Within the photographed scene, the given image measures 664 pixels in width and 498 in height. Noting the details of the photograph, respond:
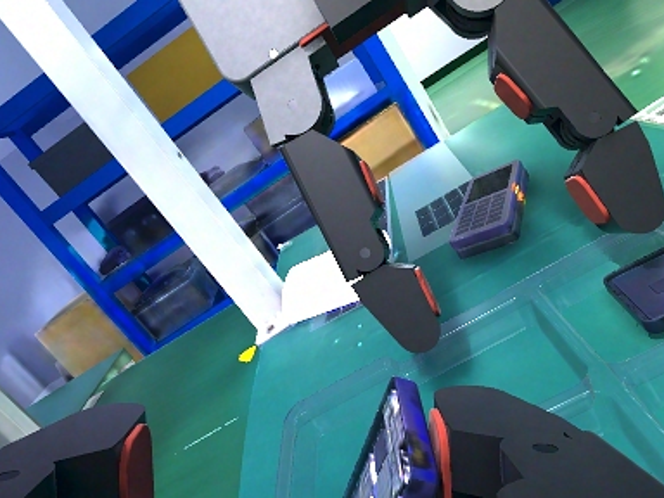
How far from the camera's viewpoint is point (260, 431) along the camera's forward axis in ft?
1.292

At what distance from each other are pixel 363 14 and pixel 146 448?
0.231 metres

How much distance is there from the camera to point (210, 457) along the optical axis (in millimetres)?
419

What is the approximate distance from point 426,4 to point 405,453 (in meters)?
0.269

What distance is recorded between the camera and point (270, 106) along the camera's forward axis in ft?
0.997

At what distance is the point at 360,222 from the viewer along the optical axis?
0.969 feet

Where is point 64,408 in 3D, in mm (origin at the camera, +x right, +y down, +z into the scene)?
(-401, 240, 774)

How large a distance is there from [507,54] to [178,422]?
0.433 metres

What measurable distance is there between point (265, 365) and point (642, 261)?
1.054 feet

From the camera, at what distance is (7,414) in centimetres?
61.5

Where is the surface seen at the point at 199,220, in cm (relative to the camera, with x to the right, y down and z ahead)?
(-13.3, -2.9, 51.9)

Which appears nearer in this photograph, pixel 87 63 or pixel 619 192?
pixel 619 192

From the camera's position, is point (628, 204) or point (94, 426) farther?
point (628, 204)

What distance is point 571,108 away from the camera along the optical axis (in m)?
0.272

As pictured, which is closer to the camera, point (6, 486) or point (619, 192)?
point (6, 486)

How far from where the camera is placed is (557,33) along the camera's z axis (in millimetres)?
273

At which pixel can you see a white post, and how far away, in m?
(227, 258), 0.534 m

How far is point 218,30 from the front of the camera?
30.7 centimetres
